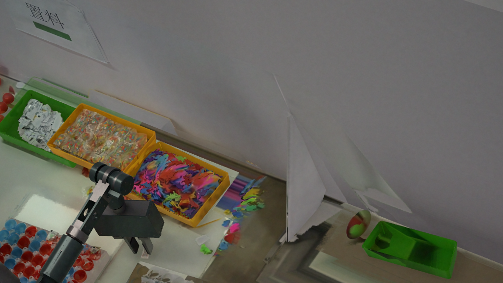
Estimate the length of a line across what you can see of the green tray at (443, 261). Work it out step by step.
Actual size: about 8.4 cm
Edge pixels: (405, 266), (415, 229)
Size in pixels = sqrt((415 - 405)^2 + (266 - 229)^2) = 38 px
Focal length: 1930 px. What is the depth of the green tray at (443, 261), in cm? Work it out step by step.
Depth = focal length * actual size / size in pixels = 1930 * 8.4 / 38 = 426.6 cm
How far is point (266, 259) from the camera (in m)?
4.288
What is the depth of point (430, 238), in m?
4.173
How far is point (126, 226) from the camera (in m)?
4.277
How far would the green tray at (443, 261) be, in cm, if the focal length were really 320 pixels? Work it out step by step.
Depth = focal length * actual size / size in pixels = 320 * 8.4 / 38 = 70.7 cm
